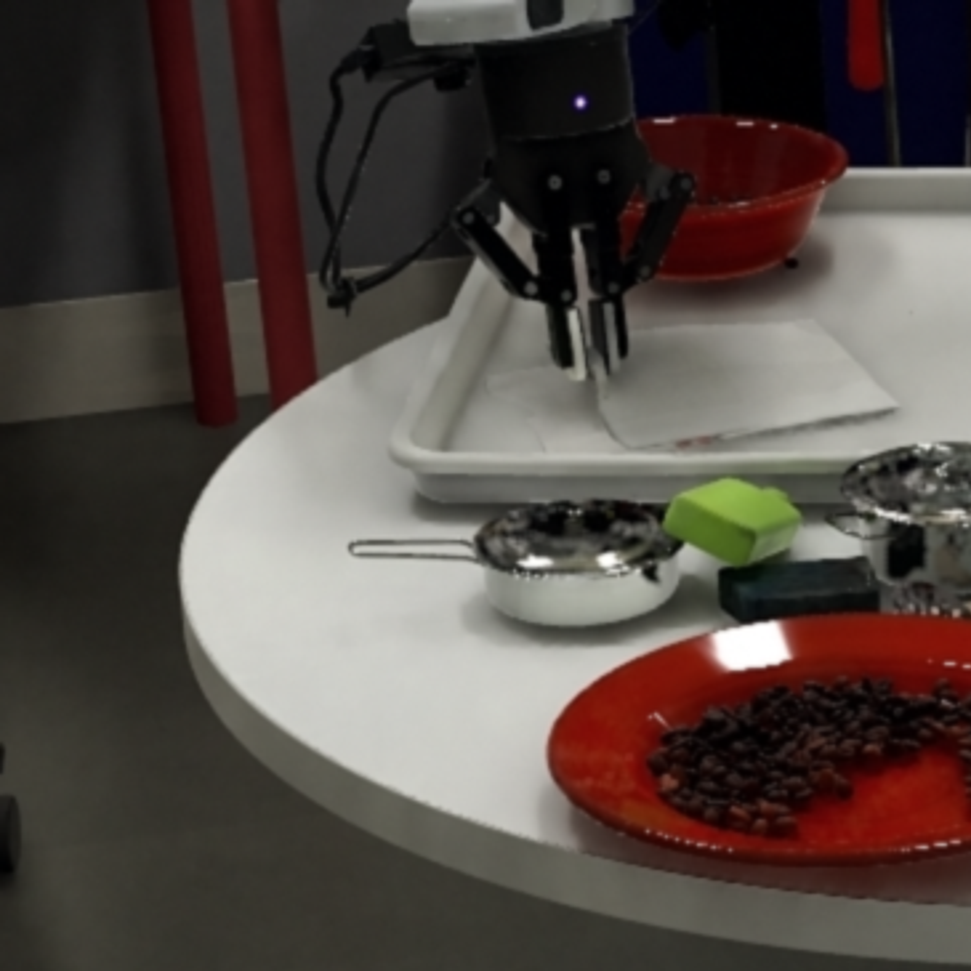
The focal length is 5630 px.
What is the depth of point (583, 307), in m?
2.989
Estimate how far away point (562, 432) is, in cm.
281.7
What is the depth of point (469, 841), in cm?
241.3
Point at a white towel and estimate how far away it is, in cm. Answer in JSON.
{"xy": [772, 363], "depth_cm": 286.9}
